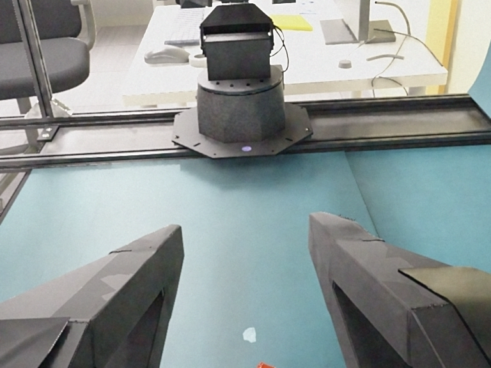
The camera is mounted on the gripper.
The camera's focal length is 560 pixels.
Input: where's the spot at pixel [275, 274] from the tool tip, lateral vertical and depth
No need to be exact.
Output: right by 4 centimeters, then down by 29 centimeters, then forward by 34 centimeters
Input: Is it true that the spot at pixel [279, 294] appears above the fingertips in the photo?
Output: no
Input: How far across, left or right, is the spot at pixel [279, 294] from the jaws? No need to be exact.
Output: right by 4 centimeters
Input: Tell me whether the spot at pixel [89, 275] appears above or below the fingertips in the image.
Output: below
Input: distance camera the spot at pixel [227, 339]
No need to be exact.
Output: 53 centimeters
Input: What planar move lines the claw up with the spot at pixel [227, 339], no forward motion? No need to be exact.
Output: left by 1 centimeter, then down by 30 centimeters
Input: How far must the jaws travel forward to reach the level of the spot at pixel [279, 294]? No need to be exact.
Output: 30 centimeters
